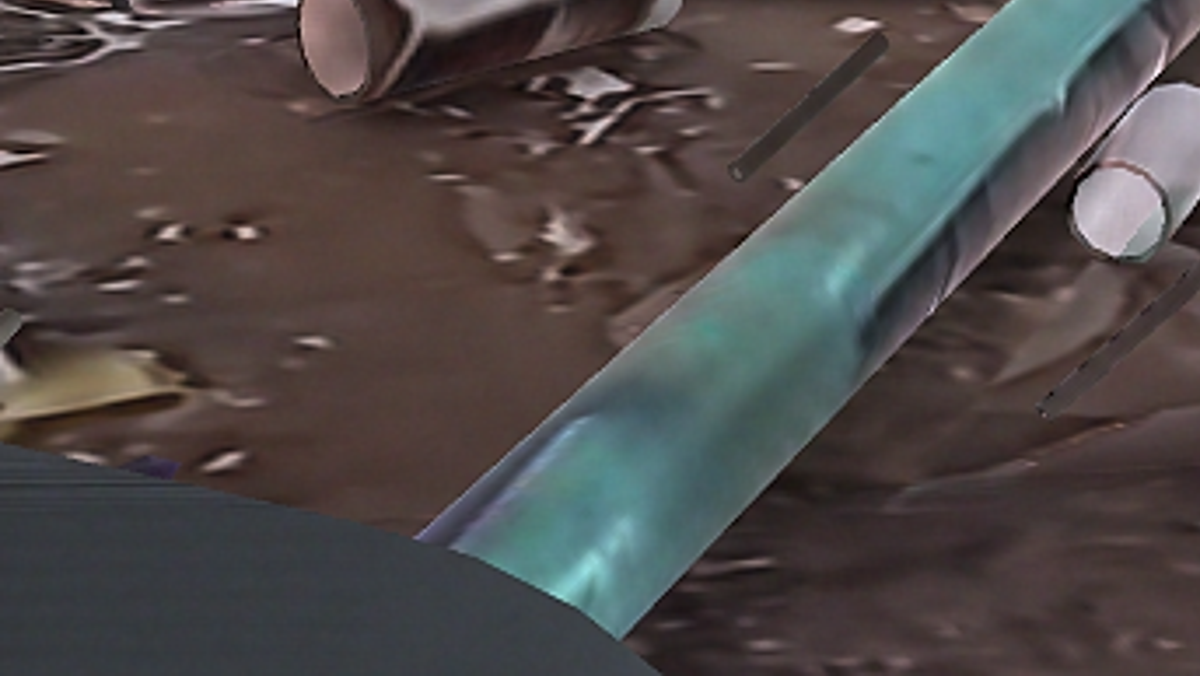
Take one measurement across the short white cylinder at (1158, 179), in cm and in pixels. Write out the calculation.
True size ≈ 2.1 cm
Edges: (1106, 137), (1192, 206)
Apparent size = √((1192 − 1106)² + (206 − 137)²) = 110 px
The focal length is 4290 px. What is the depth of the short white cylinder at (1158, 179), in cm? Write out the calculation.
Distance = focal length × true size / apparent size = 4290 × 2.1 / 110 = 81.9 cm
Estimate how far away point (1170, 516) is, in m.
0.711
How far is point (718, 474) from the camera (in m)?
0.645
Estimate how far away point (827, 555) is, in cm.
68.8
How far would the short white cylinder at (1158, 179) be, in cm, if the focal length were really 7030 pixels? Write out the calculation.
Distance = focal length × true size / apparent size = 7030 × 2.1 / 110 = 134.2 cm
